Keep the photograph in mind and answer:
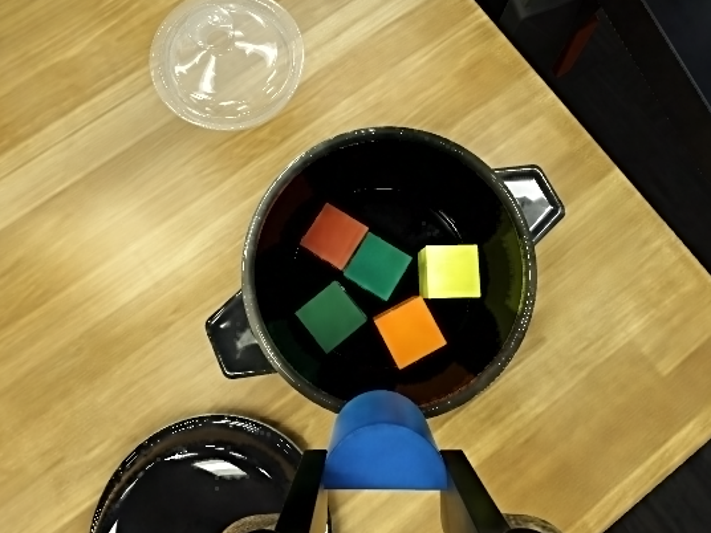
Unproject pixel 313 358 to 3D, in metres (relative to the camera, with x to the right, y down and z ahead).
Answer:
(-0.020, 0.045, 0.163)

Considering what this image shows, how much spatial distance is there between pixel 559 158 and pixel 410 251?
11.1 cm

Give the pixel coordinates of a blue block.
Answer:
(399,454)

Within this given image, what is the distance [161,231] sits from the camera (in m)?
0.198

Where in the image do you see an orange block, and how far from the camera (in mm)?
[406,326], 157 mm

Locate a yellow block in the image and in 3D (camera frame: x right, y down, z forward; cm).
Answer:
[441,273], at (4.3, 0.3, 15.9)

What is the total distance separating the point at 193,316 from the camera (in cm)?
19.3

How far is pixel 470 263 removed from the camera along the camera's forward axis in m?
0.159

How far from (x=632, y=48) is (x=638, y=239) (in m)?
0.109

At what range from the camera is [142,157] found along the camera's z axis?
20.3 centimetres

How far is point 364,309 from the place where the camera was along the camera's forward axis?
0.604 ft

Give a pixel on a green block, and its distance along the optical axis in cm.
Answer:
(381, 276), 16.0 cm

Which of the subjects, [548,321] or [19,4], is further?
[19,4]

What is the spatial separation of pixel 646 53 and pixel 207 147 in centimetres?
25.6

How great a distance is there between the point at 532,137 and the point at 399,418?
0.188 meters

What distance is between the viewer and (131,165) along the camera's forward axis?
20.2 centimetres

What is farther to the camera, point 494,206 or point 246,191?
point 246,191

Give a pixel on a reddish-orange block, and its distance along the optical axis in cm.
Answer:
(334, 239), 16.2 cm

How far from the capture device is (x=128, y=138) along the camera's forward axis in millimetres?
204

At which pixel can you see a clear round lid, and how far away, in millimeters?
(231,76), 185 millimeters

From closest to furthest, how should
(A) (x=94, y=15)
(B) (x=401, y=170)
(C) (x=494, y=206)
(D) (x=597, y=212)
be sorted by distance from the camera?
(C) (x=494, y=206) < (B) (x=401, y=170) < (D) (x=597, y=212) < (A) (x=94, y=15)

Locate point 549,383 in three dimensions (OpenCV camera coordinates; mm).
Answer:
(111, 66, 183)

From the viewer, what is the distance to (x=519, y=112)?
0.198 meters
